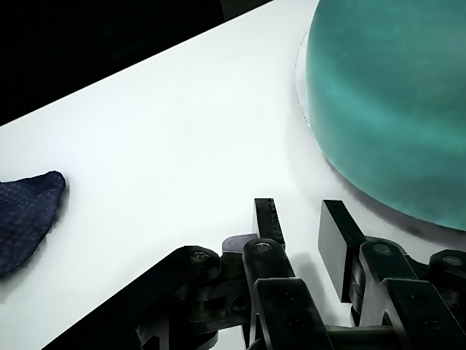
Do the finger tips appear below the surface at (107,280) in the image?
no
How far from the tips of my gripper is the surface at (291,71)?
around 5.1in
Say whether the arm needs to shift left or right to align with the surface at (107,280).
left
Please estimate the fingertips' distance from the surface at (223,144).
around 3.8in
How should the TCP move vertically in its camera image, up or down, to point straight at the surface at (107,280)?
down
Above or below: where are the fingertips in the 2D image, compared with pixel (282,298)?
above
